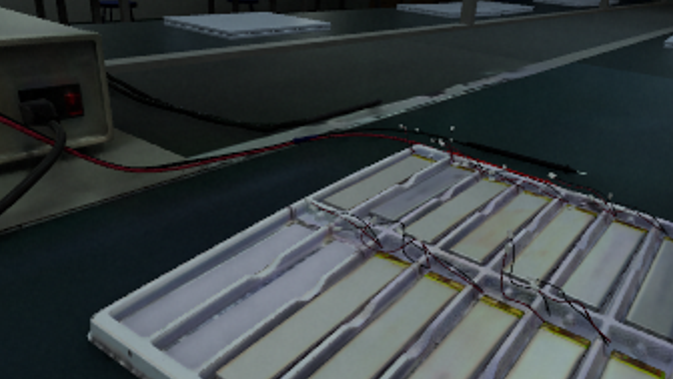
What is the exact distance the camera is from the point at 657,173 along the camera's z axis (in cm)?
53.0

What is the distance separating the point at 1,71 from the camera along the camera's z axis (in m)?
0.433

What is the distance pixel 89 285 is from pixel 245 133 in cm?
33.6

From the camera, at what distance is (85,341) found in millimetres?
272

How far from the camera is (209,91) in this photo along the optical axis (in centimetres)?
79.6

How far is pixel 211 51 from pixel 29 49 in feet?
1.930

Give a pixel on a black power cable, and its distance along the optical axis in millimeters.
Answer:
[45, 111], 438 millimeters

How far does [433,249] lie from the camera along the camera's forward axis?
1.056 feet

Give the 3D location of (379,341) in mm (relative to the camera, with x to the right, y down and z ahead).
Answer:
(21, 72, 253)

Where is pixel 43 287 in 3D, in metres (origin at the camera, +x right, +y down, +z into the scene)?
(-0.167, 0.056, 0.312)

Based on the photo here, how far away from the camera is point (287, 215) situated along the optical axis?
36.3 cm

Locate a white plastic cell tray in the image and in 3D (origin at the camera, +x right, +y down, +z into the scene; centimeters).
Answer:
(195, 315), at (-7.0, 6.3, 27.0)

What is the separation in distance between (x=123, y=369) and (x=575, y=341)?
0.709 feet

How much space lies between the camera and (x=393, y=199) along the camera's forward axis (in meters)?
0.387

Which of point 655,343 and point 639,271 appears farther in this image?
point 639,271

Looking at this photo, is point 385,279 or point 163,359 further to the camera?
point 385,279

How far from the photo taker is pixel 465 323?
26.5cm

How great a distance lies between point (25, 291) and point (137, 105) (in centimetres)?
44.4

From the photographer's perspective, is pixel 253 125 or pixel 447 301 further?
pixel 253 125
